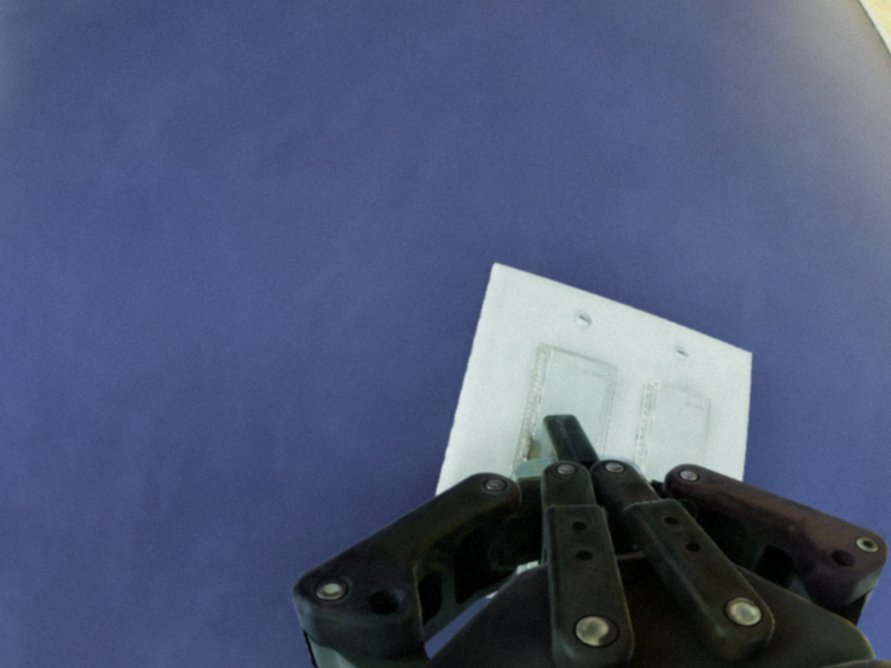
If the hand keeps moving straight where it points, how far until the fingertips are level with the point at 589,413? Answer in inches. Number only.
0.8
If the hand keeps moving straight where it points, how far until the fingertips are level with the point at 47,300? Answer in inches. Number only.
0.7
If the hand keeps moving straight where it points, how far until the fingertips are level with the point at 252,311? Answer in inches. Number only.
1.1
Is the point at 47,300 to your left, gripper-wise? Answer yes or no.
yes
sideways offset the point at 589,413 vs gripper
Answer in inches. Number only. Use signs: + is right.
0.6
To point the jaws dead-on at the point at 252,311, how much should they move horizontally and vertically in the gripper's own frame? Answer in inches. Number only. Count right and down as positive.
[-4.4, -1.6]
